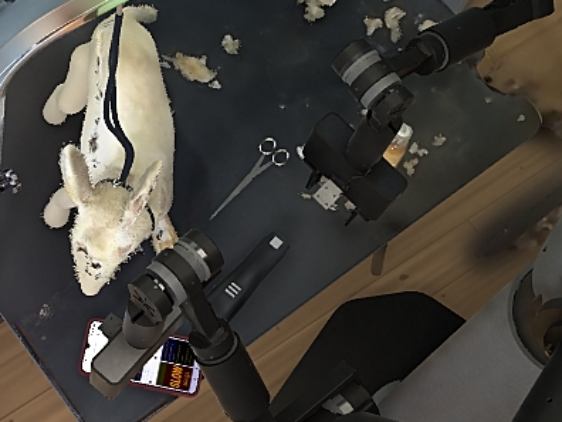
Prompt: Tell me the distance between the black hair clipper at 240,283 and the surface at 376,311. Answer in meters. Digits only.
Response: 0.8

Prompt: please estimate depth for the black hair clipper at 240,283
Answer in meters. Digits only.
Response: 2.0

Prompt: Distance, the silver grooming scissors at 254,171 to the surface at 405,306 in meters? Digits only.
Response: 0.8

Prompt: Depth estimate for the surface at 189,378, please. Answer in meters. Digits only.
Response: 1.9

Prompt: Would the silver grooming scissors at 254,171 be more than 3.6 m from the camera in this shot? True or false?
Response: false

Prompt: Depth estimate for the surface at 434,56, please. Answer in meters. Digits only.
Response: 1.8

Prompt: What distance separates the surface at 277,255 from the camera in meters? Digits only.
Response: 2.0

